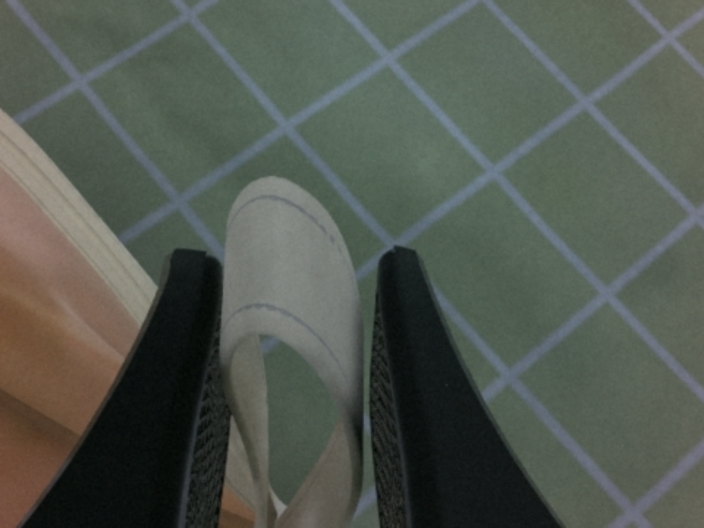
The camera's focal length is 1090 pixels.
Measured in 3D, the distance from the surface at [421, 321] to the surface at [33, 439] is 17 cm.
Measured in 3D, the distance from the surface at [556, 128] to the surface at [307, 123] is 8 cm.
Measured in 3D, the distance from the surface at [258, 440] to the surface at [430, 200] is 18 cm.
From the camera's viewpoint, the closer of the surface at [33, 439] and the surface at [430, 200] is the surface at [33, 439].
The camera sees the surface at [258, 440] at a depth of 14 cm.
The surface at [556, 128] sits 33 cm from the camera.
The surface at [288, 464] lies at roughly 28 cm from the camera.
